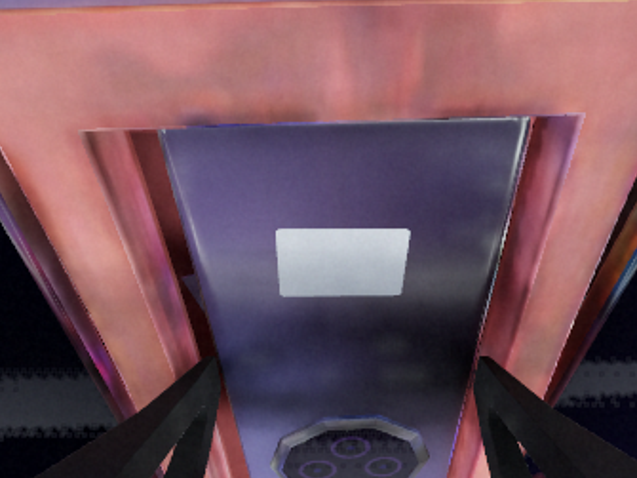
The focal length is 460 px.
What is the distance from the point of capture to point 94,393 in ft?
0.419

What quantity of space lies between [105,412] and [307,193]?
0.298 ft

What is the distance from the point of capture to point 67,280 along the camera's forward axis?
0.107 meters

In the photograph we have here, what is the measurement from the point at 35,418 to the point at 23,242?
2.75 inches

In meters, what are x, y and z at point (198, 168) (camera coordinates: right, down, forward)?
(-0.025, -0.015, 0.097)

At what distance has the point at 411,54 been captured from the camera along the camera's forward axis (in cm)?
7.6

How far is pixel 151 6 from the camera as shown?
73mm

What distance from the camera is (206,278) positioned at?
0.114 meters

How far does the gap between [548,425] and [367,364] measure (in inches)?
2.07

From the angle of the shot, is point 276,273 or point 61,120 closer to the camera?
point 61,120

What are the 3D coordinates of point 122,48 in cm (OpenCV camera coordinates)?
(-3.1, -3.0, 7.6)

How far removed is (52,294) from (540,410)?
0.369 feet

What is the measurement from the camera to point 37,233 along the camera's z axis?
96mm

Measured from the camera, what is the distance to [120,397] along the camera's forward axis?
0.442 ft

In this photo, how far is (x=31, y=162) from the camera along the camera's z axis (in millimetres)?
87

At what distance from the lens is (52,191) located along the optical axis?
9.1 centimetres

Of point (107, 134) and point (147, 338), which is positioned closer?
point (107, 134)

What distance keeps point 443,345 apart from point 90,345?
9.5cm

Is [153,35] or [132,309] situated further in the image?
[132,309]

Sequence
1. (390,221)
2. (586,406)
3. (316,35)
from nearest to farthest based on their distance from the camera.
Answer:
(316,35) < (390,221) < (586,406)

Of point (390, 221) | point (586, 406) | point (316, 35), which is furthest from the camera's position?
point (586, 406)

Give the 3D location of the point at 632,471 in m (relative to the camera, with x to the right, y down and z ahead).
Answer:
(0.057, 0.042, 0.079)

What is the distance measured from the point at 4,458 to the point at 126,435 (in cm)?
8.6
